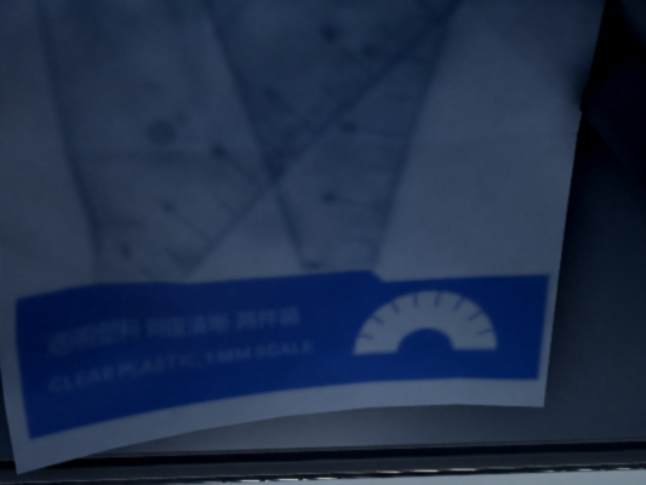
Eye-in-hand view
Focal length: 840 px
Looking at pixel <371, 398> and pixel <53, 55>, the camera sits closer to pixel <53, 55>.
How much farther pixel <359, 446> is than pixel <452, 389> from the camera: 0.023 m.
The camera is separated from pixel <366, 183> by 0.108 m.
